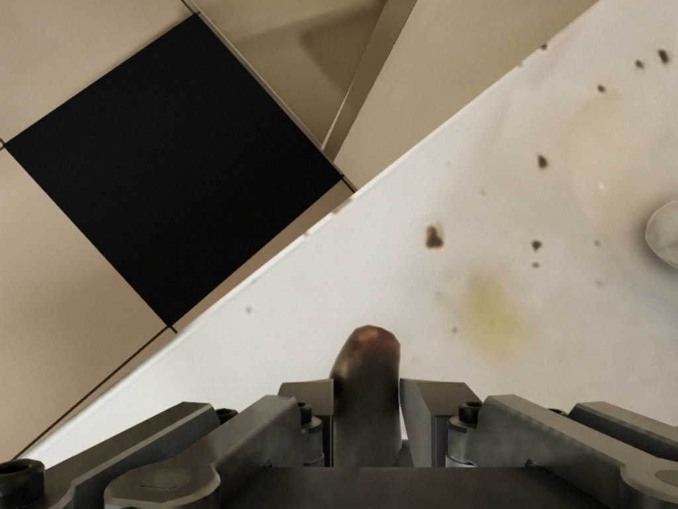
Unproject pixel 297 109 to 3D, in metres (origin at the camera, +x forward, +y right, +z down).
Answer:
(1.121, -0.086, -0.303)

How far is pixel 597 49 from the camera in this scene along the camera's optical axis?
0.278 m

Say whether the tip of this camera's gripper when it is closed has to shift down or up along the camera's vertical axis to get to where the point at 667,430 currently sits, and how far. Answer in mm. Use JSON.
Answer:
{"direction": "up", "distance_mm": 20}

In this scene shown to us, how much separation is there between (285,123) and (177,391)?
1003 mm

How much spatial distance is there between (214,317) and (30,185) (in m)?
0.990

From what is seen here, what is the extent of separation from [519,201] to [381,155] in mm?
730

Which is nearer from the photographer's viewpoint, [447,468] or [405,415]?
[447,468]

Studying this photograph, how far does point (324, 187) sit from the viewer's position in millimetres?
1151

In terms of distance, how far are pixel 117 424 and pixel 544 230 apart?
203mm

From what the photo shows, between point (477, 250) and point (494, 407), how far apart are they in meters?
0.169

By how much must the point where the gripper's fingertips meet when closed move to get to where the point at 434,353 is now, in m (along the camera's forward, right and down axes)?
(0.071, 0.033, 0.001)

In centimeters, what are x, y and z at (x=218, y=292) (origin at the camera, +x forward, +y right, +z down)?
(107.2, -24.1, 7.6)

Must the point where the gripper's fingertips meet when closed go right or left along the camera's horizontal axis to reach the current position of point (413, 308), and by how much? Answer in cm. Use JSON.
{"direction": "right", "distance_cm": 2.4}

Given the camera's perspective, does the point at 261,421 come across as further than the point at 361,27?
No

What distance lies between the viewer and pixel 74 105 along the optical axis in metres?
1.071

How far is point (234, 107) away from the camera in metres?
1.138

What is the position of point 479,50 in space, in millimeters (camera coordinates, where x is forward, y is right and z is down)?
(606, 159, -230)

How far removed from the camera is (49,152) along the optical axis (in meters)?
1.048

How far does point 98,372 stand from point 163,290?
19.0 cm

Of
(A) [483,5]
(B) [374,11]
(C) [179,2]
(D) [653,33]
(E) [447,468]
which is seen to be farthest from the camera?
(C) [179,2]

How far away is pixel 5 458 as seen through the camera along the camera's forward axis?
0.953 m

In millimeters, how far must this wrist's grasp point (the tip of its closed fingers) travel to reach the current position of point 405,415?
20

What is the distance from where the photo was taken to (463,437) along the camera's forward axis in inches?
3.70

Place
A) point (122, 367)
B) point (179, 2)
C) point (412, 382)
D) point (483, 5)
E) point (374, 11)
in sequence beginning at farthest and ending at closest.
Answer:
1. point (179, 2)
2. point (122, 367)
3. point (374, 11)
4. point (483, 5)
5. point (412, 382)

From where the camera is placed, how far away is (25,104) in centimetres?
105.3

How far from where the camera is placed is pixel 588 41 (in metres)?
0.277

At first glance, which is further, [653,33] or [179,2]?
[179,2]
